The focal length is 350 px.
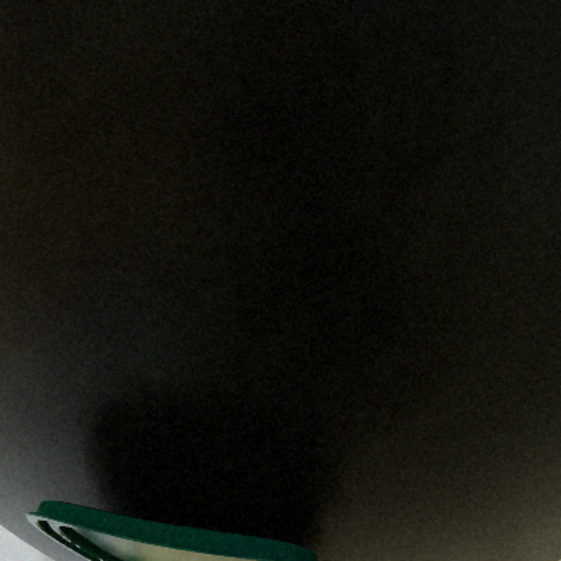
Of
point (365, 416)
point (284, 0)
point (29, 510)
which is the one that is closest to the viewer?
point (284, 0)

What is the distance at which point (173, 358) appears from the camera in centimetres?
6.2

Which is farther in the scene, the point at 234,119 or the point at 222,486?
the point at 222,486

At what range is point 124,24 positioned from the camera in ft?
0.132

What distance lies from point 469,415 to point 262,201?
0.059 m

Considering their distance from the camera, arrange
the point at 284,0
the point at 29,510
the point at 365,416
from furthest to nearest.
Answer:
1. the point at 29,510
2. the point at 365,416
3. the point at 284,0

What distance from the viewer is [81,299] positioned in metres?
0.059

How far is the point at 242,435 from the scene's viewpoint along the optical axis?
0.225 feet

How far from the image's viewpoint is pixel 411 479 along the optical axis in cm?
7.1

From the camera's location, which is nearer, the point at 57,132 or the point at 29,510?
the point at 57,132

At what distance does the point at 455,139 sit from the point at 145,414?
7.8 centimetres

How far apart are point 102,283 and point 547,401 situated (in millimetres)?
96

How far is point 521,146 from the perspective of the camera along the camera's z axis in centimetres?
4.2

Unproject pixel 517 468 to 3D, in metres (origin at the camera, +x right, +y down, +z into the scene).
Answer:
(0.064, 0.049, 0.069)

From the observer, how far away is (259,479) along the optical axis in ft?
0.245

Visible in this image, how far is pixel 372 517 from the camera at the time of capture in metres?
0.079

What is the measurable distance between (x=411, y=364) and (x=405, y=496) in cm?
4.5

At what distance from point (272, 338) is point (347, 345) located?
13 millimetres

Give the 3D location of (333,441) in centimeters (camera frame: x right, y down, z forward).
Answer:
(1.1, 3.4, 6.7)

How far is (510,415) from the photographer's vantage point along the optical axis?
6.1cm

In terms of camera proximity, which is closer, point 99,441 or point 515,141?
point 515,141

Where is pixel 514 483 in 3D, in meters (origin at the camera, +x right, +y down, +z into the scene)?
(0.067, 0.056, 0.071)

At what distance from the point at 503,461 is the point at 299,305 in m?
0.069
